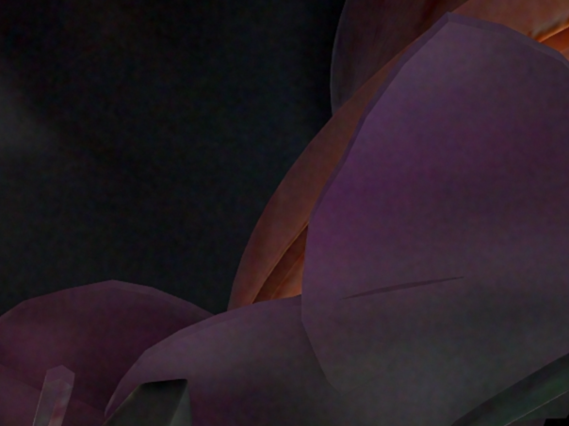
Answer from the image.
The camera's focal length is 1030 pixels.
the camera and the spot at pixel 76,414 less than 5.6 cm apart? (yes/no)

no

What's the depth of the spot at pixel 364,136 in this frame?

8.4 cm

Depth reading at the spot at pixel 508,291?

10.6 cm

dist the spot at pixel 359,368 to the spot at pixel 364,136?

4.0 cm

